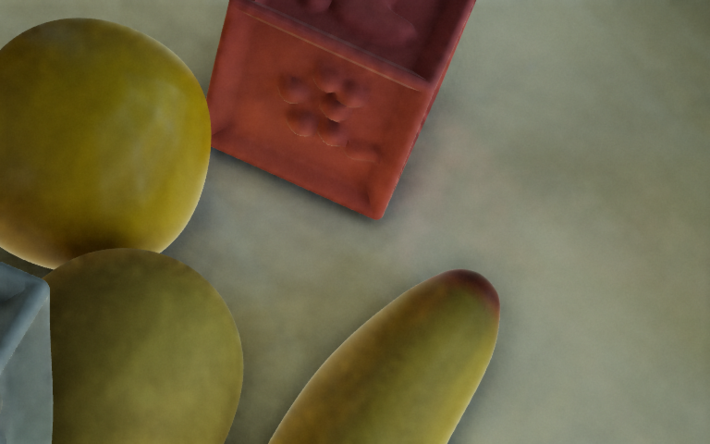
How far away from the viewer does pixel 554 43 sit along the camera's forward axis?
427 mm

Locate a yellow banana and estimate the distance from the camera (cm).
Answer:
[418,397], 30.5 cm

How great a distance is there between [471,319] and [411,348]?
0.071ft

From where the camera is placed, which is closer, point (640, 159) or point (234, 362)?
point (234, 362)

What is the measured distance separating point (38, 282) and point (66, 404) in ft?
0.208

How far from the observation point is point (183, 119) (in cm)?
31.5

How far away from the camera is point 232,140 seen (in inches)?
14.63

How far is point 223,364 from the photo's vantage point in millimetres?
290

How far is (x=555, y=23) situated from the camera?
0.432 meters

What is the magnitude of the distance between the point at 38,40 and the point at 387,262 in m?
0.109

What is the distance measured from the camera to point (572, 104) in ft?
1.358

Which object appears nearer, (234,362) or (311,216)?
(234,362)

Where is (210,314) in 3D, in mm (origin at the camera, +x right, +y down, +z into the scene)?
(-30, 19, 291)

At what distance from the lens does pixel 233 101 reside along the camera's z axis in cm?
36.3

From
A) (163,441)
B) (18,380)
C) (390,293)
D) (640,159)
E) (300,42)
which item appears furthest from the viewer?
(640,159)

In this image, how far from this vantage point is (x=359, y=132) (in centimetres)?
35.5

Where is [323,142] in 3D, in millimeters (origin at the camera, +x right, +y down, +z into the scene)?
(-8, -21, 363)

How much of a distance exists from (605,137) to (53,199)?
0.577 ft
